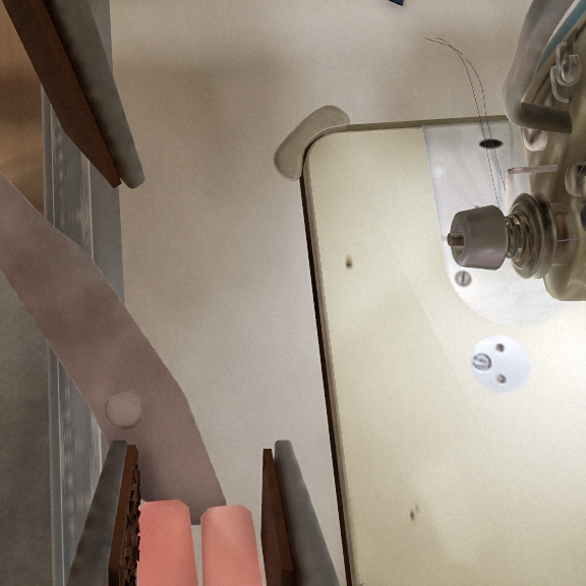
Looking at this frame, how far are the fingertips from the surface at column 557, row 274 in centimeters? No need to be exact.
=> 13 cm
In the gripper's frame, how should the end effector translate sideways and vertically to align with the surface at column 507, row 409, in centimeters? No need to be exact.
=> right: 13 cm and down: 5 cm
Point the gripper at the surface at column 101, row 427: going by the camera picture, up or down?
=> up
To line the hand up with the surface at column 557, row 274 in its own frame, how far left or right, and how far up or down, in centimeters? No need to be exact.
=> right: 11 cm and up: 3 cm
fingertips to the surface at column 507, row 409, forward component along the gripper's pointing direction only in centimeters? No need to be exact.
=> 14 cm
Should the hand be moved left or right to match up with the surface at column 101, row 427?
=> left
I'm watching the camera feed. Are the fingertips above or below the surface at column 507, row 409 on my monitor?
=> below
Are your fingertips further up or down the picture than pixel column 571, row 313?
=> down
